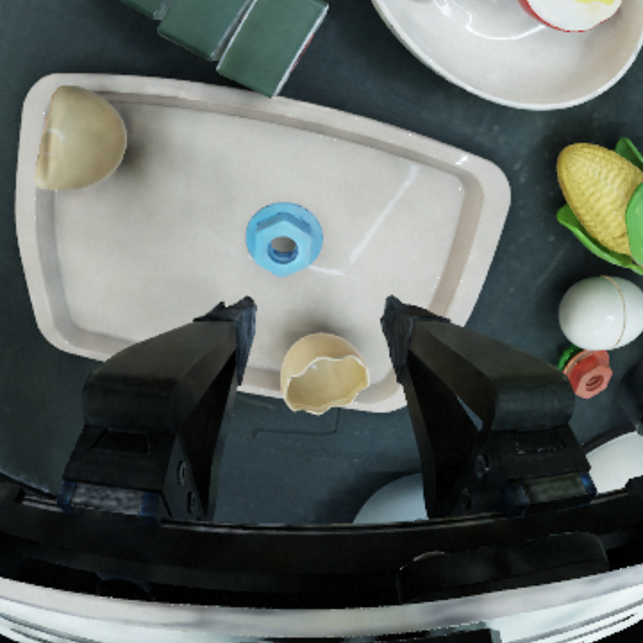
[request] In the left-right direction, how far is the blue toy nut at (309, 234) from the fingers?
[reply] 0.3cm to the left.
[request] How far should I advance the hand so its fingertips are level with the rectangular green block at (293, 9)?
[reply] 1.4cm.
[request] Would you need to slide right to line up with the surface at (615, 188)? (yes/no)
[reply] Yes.
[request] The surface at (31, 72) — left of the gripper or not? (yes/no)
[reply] Yes.
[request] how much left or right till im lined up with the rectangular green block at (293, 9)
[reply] 0.9cm to the left.
